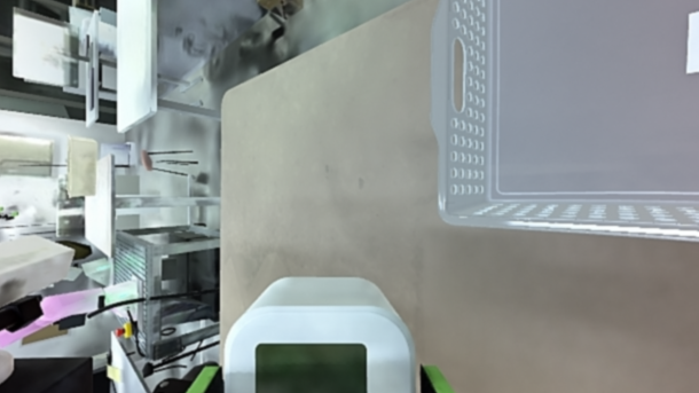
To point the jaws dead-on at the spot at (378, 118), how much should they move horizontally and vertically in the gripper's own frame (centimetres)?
Right by 6.0 centimeters and up by 17.0 centimeters
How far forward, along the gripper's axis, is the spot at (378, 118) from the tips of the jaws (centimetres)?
18.9 centimeters
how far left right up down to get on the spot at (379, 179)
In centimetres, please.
Right by 6.1 centimeters and up by 10.1 centimeters
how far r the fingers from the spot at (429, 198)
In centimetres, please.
19.7 centimeters
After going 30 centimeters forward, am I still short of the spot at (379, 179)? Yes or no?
No
